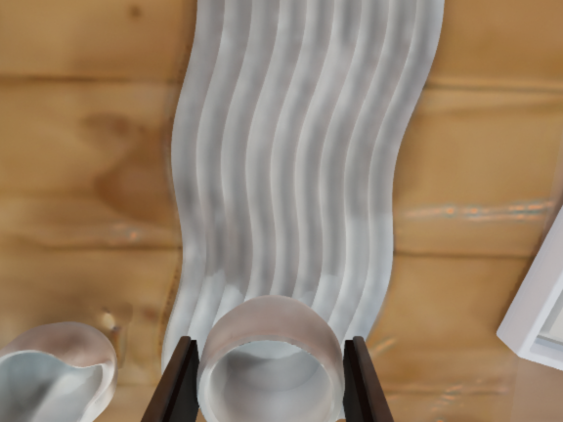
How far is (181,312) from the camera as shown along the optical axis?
18.5 cm

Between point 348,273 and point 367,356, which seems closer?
point 367,356

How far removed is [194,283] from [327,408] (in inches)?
3.79

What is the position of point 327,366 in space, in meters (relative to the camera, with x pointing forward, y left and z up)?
(0.112, -0.016, -0.055)

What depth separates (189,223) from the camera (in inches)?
6.75

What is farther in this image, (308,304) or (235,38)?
(308,304)

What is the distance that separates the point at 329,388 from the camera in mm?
126

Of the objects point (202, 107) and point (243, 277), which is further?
point (243, 277)

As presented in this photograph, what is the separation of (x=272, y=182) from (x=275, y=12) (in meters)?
0.082

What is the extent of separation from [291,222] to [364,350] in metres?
0.075

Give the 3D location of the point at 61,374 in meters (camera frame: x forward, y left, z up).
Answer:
(0.195, 0.134, -0.100)

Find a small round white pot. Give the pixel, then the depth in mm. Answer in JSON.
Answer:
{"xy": [298, 392], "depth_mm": 141}

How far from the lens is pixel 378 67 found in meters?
0.150

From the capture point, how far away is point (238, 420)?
0.128m

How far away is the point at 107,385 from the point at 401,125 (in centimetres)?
20.3

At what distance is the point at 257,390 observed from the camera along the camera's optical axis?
0.144 meters

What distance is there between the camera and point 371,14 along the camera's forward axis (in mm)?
147

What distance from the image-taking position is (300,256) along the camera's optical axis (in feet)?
0.565
